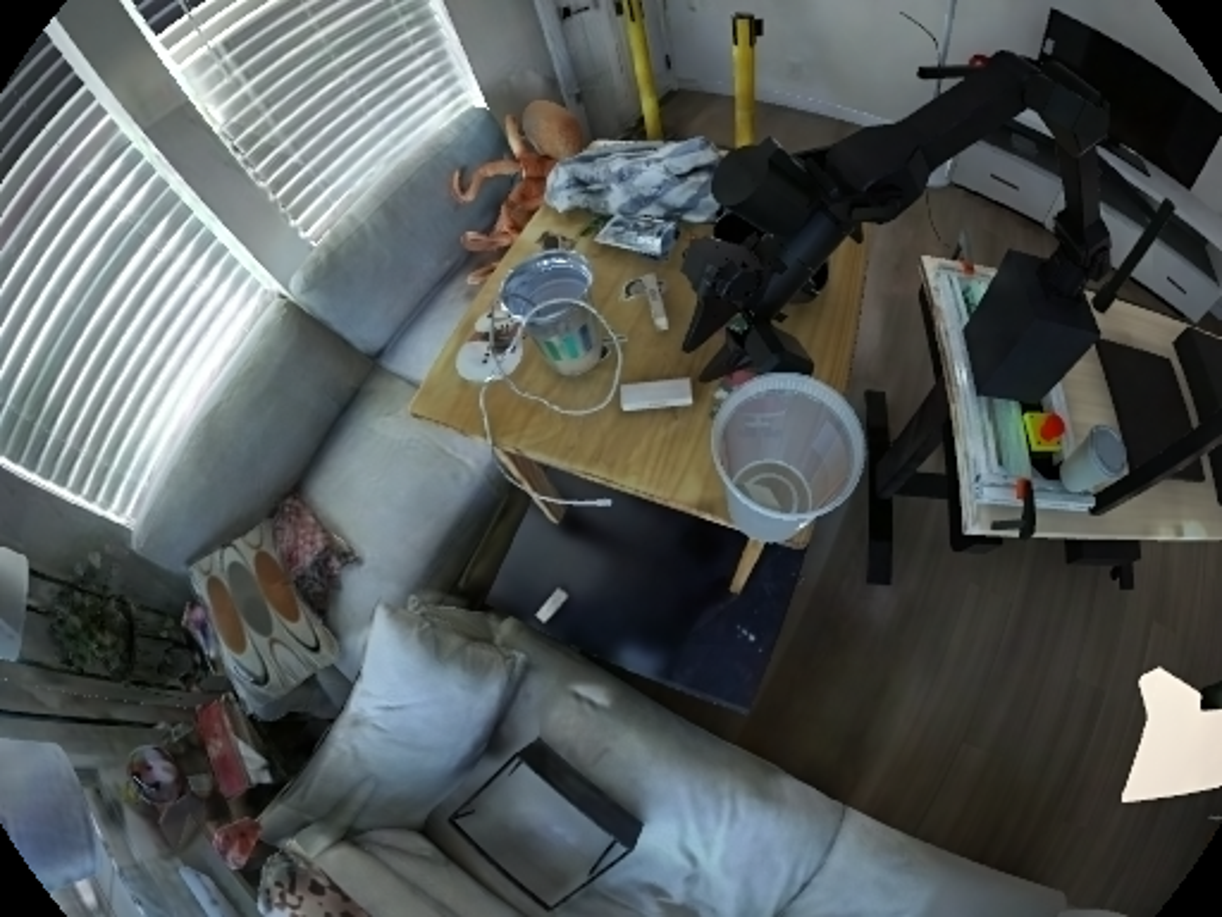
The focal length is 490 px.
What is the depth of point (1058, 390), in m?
0.641
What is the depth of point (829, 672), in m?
1.175
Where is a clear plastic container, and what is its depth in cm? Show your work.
Pixel: (784, 426)
Endpoints: (768, 372), (809, 522)
Size in pixels = √((809 − 768)² + (522 − 372)²) = 156 px
Physical size ≈ 12.0 cm
Distance from the camera = focal length × physical size ÷ size in pixels = 490 × 12.0 ÷ 156 = 37.7 cm
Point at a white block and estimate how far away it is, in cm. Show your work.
Pixel: (664, 392)
Endpoints: (621, 397), (691, 390)
Size in pixels = √((691 − 621)² + (397 − 390)²) = 70 px
Physical size ≈ 7.6 cm
Distance from the camera = focal length × physical size ÷ size in pixels = 490 × 7.6 ÷ 70 = 53.2 cm
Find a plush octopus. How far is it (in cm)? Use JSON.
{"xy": [557, 122], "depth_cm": 125.0}
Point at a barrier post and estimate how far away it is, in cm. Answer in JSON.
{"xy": [745, 70], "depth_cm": 107.4}
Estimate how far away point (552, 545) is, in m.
1.054
